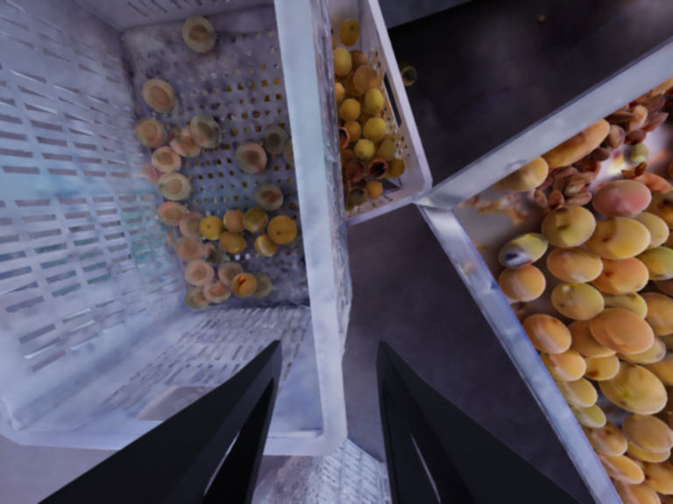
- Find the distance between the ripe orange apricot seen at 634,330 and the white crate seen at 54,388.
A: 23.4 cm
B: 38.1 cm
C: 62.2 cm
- C
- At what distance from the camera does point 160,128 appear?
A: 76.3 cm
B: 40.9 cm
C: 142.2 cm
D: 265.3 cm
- B
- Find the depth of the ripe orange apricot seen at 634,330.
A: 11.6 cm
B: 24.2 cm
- B
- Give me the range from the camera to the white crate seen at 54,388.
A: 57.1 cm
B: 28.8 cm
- B
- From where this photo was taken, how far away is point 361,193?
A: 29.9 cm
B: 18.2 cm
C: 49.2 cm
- C
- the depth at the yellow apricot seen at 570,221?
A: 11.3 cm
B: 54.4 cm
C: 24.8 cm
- C
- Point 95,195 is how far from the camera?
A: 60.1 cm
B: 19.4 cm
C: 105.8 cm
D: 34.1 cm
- D
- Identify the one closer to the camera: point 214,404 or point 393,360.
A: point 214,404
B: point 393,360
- A
